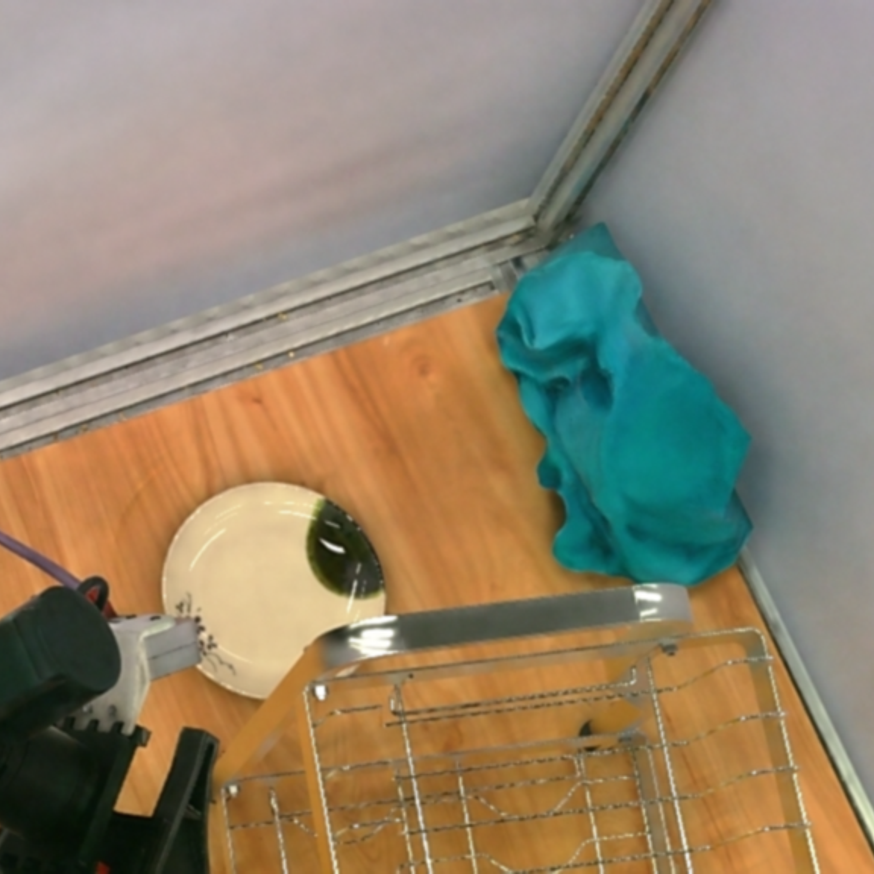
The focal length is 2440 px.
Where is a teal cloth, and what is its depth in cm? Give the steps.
Location: (603, 454)
Edge pixels: (512, 292), (708, 577)
Apparent span = sqrt((708 - 512)^2 + (577 - 292)^2) = 346 px
Actual span ≈ 23.5 cm
Depth = focal length * actual span / apparent span = 2440 * 23.5 / 346 = 165.7 cm
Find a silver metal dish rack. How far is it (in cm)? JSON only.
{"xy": [387, 638], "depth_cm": 121.7}
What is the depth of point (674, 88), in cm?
160.9
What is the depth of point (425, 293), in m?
1.75
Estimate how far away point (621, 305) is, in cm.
166.3
